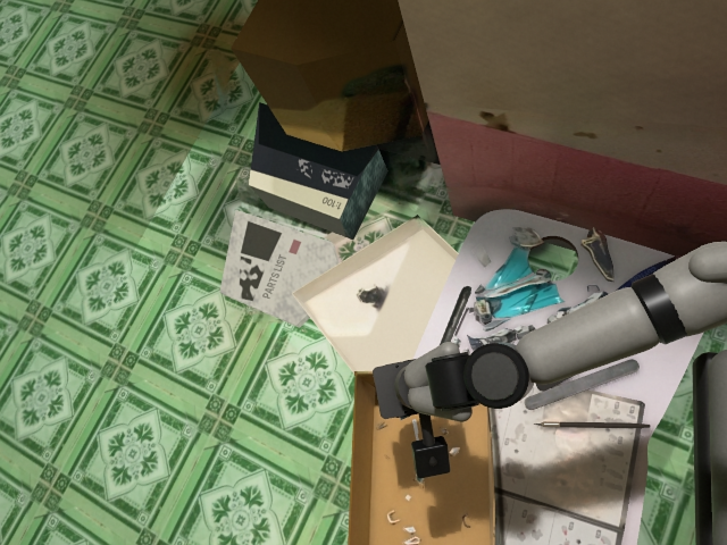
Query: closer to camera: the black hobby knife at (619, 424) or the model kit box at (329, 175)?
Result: the black hobby knife
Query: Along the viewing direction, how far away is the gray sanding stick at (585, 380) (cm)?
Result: 91 centimetres
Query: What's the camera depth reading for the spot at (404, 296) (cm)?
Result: 132 centimetres
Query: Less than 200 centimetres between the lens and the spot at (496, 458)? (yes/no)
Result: yes
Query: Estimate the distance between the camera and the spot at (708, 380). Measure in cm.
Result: 106 centimetres
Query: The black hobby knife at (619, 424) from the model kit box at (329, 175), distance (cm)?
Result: 79 centimetres
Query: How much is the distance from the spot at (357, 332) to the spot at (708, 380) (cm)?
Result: 69 centimetres
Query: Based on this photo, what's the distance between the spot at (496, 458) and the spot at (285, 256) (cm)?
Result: 76 centimetres
